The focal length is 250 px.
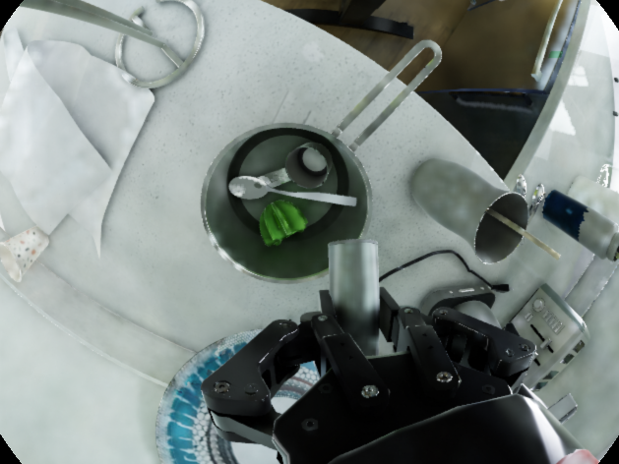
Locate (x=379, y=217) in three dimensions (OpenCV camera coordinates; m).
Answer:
(0.104, -0.021, 0.368)

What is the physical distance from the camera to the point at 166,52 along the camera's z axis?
23.3cm

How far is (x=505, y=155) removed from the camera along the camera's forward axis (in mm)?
415

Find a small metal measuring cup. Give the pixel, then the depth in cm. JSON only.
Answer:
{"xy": [310, 162], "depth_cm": 31.0}

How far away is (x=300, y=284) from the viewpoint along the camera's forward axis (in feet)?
1.358

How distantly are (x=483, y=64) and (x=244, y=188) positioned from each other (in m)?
0.824

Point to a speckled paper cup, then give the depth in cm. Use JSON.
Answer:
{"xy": [34, 238], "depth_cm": 29.6}

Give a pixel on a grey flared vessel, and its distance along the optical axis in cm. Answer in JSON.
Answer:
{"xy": [430, 188], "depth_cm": 28.7}

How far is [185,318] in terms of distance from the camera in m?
0.438

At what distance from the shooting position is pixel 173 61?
0.241 meters

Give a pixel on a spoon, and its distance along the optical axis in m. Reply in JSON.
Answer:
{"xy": [242, 186], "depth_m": 0.319}

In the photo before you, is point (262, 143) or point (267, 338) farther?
point (262, 143)

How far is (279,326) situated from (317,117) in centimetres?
26.7

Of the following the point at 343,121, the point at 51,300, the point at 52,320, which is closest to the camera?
the point at 343,121

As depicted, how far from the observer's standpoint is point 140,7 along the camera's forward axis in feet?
0.630

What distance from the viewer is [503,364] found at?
0.068m

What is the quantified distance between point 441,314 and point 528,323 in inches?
25.52

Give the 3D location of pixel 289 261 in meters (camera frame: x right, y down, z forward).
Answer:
(-0.024, 0.036, 0.314)

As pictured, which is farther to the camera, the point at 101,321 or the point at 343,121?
the point at 101,321

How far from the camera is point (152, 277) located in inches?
15.45

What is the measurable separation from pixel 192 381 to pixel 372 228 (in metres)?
0.391

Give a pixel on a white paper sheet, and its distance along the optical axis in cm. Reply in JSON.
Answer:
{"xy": [45, 119], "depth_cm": 20.5}
